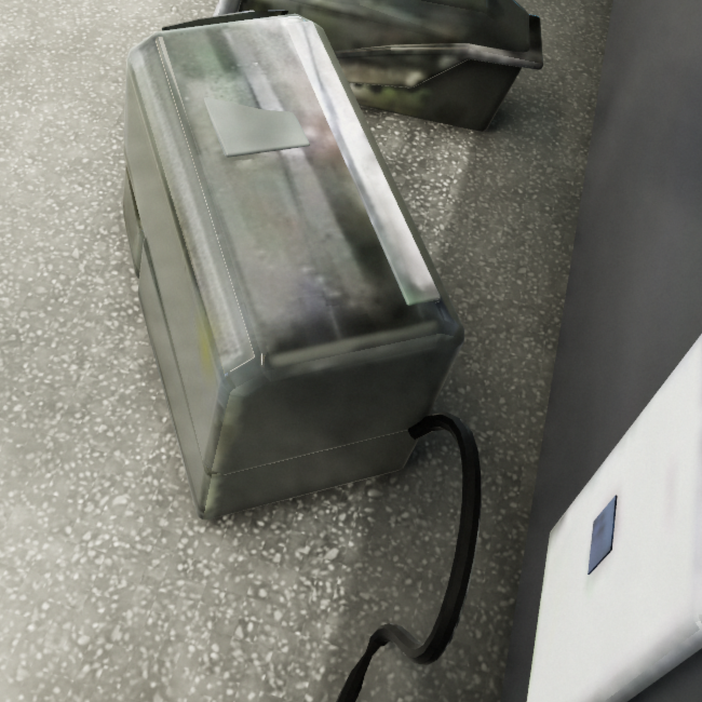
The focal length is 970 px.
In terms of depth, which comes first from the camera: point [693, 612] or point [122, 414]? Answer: The closer one is point [693, 612].
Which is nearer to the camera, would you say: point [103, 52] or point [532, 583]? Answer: Point [532, 583] is nearer.
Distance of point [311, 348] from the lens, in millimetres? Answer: Its depth is about 278 mm.
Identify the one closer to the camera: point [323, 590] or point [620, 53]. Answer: Point [323, 590], by the look of it.
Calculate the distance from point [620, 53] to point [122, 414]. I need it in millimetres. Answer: Best guess: 305 mm.
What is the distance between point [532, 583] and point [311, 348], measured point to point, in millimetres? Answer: My estimate is 122 mm.
